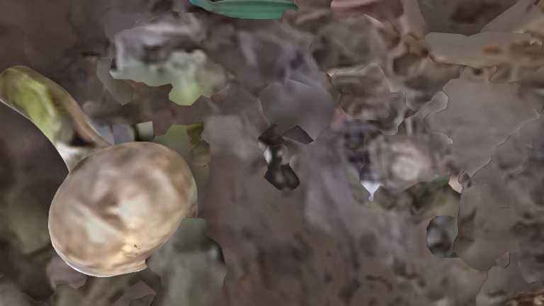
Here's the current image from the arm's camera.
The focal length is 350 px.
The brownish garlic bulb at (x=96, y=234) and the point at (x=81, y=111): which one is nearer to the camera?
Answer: the brownish garlic bulb at (x=96, y=234)
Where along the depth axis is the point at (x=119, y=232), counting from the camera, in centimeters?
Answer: roughly 10.9 cm
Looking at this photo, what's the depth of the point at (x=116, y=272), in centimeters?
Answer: roughly 11.9 cm
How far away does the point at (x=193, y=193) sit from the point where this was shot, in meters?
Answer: roughly 0.128 m
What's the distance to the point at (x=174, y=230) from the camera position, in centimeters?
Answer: roughly 12.3 cm
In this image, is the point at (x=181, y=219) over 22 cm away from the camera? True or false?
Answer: false
